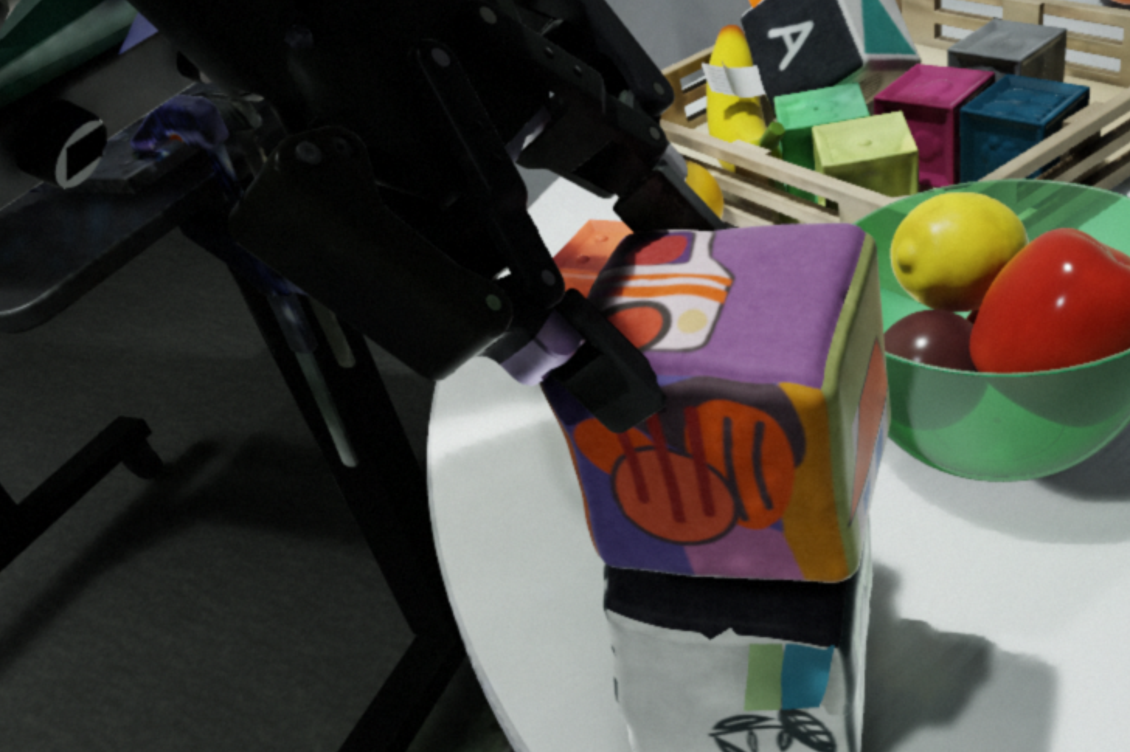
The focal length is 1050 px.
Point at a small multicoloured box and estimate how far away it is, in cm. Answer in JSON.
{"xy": [775, 442], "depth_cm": 25.9}
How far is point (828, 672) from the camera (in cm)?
30.9
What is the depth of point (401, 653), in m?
1.451
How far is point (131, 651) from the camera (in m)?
1.554
